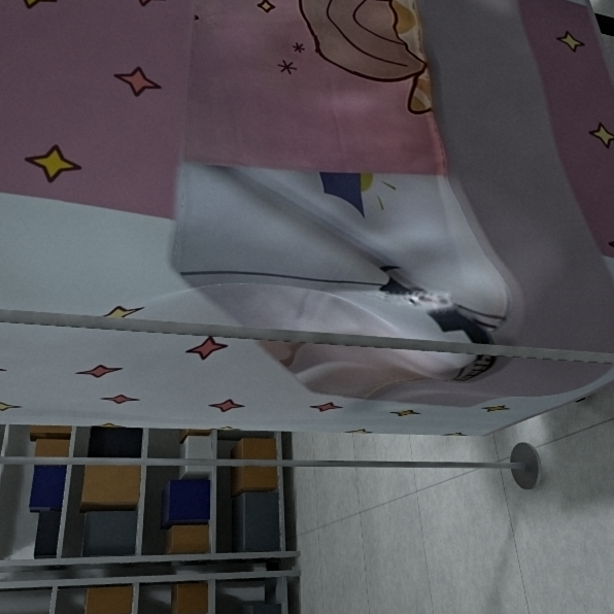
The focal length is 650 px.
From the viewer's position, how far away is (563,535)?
6.478 feet

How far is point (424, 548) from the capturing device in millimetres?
2706

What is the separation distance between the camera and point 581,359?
1.146 metres

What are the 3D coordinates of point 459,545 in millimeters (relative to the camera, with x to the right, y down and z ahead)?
(550, 838, 2474)

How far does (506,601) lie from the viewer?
2.209m

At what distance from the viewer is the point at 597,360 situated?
1156mm

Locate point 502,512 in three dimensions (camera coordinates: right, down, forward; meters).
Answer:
(0.641, 0.658, 2.247)

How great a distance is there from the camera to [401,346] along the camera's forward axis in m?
1.037

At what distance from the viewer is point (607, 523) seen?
181.7 centimetres

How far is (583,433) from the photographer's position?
6.260 feet

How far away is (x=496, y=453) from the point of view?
2.293 m
